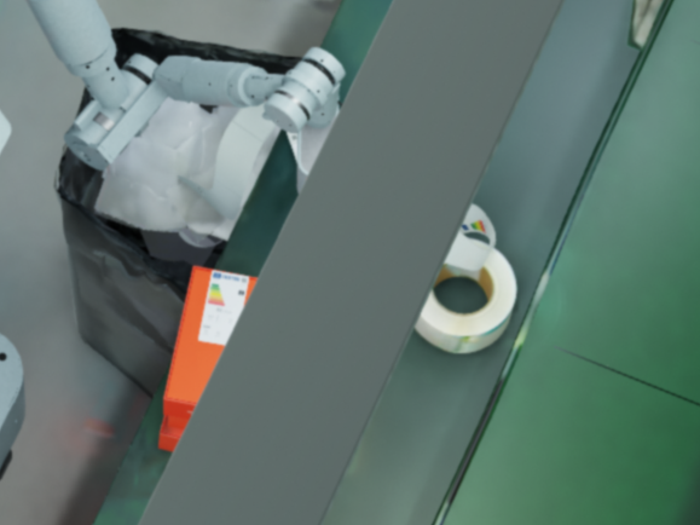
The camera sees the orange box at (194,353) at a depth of 4.07m.
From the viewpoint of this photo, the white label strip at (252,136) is 4.39m away.
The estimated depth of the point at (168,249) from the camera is 4.75m.
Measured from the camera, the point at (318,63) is 3.83m away.
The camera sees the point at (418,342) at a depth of 4.27m.
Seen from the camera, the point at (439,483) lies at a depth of 4.20m.
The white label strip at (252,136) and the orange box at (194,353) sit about 0.43m from each other.
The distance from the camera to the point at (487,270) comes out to 4.25m.
